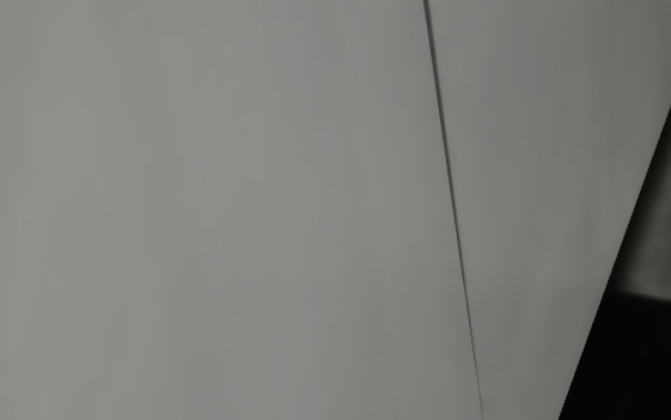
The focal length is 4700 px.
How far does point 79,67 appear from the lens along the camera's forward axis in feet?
3.924

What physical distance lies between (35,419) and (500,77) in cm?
42.7

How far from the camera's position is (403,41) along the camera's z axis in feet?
4.840

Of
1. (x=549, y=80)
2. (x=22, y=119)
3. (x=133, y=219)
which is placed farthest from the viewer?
(x=549, y=80)

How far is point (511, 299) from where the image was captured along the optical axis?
1.650m

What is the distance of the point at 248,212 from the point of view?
4.416 ft

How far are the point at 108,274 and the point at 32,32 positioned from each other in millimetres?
99

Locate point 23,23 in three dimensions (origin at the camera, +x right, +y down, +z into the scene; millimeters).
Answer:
(-77, -46, 1154)

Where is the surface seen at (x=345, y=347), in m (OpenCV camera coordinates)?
(0.003, 0.043, 1.458)

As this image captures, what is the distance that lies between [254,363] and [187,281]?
0.247 feet

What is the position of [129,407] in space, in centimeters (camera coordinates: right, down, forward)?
(-5.6, 5.3, 126.9)

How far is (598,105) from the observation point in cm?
173.5

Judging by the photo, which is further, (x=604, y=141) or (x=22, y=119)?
(x=604, y=141)

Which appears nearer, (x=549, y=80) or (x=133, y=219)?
(x=133, y=219)

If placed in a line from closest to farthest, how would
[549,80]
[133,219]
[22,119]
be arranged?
[22,119]
[133,219]
[549,80]

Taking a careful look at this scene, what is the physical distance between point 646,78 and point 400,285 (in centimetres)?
32.0

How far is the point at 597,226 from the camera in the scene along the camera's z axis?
69.32 inches

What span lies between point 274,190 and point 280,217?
12 mm

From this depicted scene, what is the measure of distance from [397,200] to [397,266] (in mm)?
23

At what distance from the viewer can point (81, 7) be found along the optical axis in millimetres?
1192

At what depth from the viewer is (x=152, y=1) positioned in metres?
1.243

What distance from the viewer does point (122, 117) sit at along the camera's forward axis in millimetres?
1232
